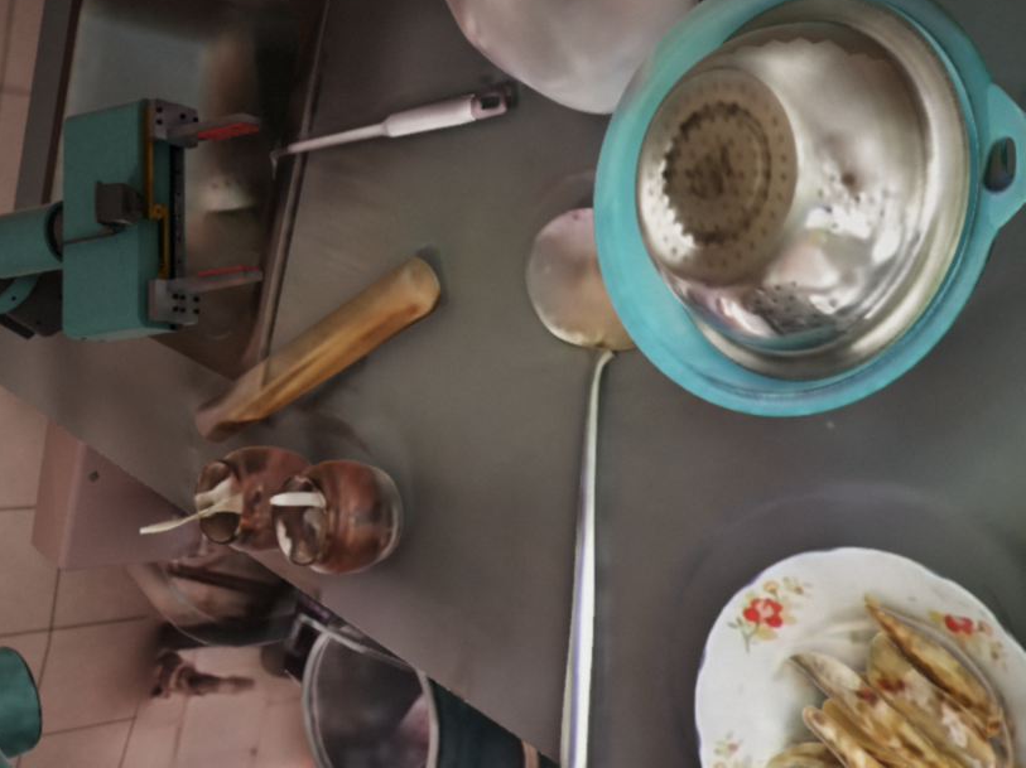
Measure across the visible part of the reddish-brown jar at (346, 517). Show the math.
True size ~ 9.6 cm
Opposite edges: (272, 517), (402, 517)
Size in the image = 402 - 272 = 130 px
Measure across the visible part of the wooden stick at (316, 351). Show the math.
True size ~ 4.2 cm
Opposite edges: (302, 331), (333, 375)
Size in the image = sqrt((333 - 302)**2 + (375 - 331)**2) = 54 px
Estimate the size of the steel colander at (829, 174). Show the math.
True size ~ 16.0 cm
Opposite edges: (677, 300), (950, 74)
Size in the image = sqrt((950 - 677)**2 + (300 - 74)**2) = 354 px
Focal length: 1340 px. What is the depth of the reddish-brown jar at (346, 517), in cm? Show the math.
Distance = focal length * true size / size in the image = 1340 * 9.6 / 130 = 99.0 cm
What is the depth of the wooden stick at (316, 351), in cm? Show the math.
Distance = focal length * true size / size in the image = 1340 * 4.2 / 54 = 104.2 cm
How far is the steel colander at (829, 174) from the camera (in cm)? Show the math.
Distance = focal length * true size / size in the image = 1340 * 16.0 / 354 = 60.6 cm
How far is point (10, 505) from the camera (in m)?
1.56
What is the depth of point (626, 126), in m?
0.73
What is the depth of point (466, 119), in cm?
93.8
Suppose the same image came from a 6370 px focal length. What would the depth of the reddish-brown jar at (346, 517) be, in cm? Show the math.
Distance = focal length * true size / size in the image = 6370 * 9.6 / 130 = 470.4 cm
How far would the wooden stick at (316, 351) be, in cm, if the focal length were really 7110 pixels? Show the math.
Distance = focal length * true size / size in the image = 7110 * 4.2 / 54 = 553.0 cm
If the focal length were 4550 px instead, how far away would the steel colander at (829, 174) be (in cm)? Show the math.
Distance = focal length * true size / size in the image = 4550 * 16.0 / 354 = 205.6 cm
